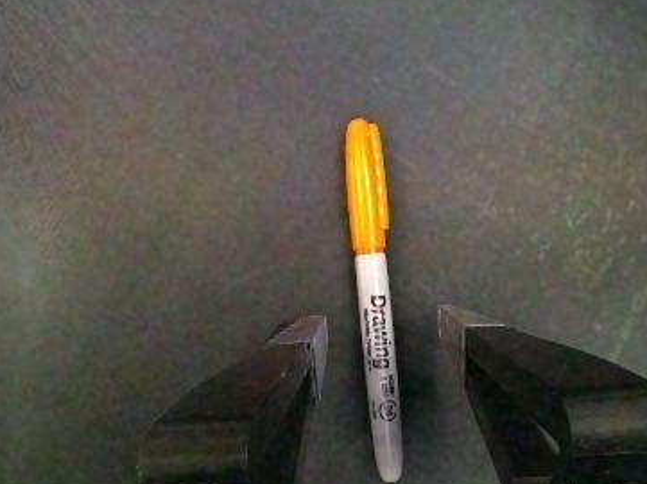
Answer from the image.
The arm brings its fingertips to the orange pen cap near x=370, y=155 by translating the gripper 0.1 in left, 2.1 in up and 1.2 in forward.
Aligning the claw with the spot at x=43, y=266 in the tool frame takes 5.2 in left and 0.5 in up.
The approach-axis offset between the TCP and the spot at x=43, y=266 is 0.9 in.
